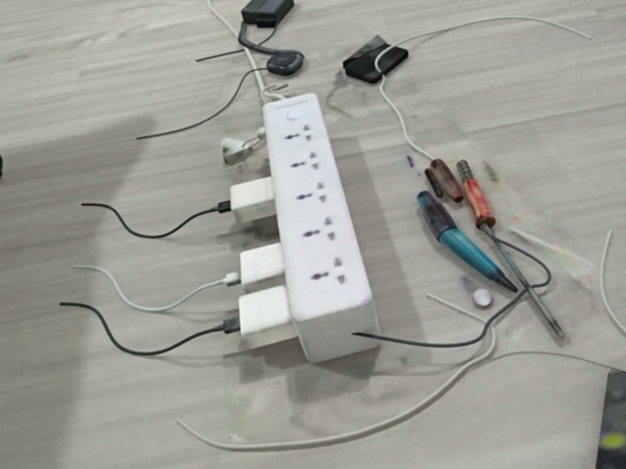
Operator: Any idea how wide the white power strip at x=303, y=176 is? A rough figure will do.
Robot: ~7 cm
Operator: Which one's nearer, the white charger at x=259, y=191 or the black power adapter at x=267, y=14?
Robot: the white charger
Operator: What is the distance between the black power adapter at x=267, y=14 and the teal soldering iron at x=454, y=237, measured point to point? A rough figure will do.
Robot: ~61 cm
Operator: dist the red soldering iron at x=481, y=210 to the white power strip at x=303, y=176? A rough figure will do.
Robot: ~19 cm
